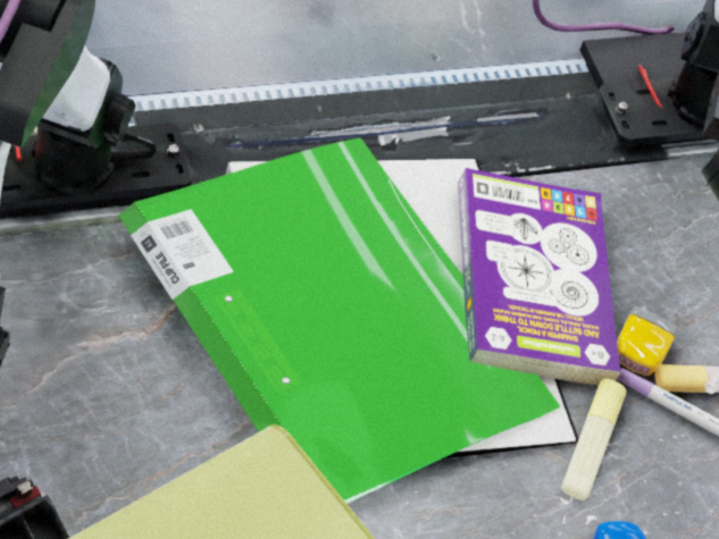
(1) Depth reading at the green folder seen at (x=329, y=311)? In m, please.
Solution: 1.53 m
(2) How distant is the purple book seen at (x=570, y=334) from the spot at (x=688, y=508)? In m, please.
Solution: 0.18 m
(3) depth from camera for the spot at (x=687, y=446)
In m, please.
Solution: 1.55 m
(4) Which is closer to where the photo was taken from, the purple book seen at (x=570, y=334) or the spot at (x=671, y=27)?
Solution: The purple book seen at (x=570, y=334)
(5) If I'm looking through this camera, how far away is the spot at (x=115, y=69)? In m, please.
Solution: 1.46 m
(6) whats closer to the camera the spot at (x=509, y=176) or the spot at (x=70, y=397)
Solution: The spot at (x=70, y=397)
